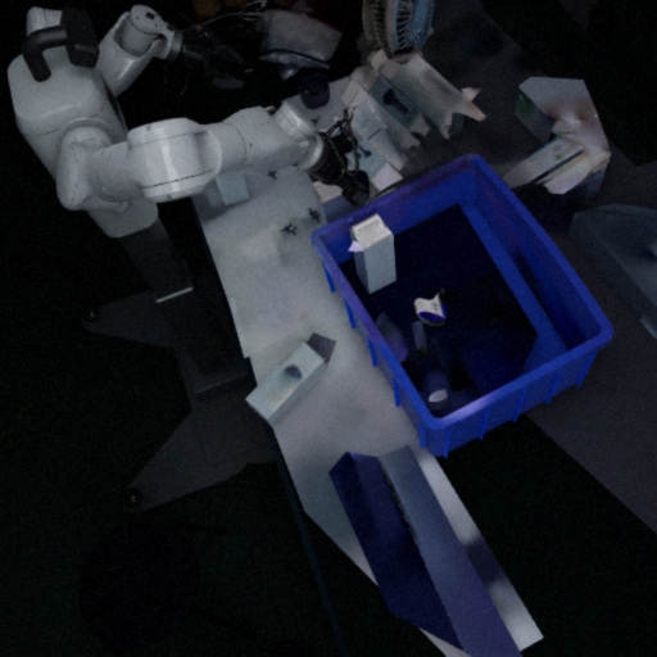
In terms of distance from the camera, by what margin does pixel [220, 597] exceed the blue plastic crate at pixel [572, 321]?

64 cm.

Where along the depth axis is pixel [434, 624], counting from the camera?

132 cm.

Report the depth difference of pixel [162, 105] with respect to pixel [221, 288].

33 cm.

distance from the blue plastic crate at pixel [572, 321] to pixel [597, 252]?

24 cm.

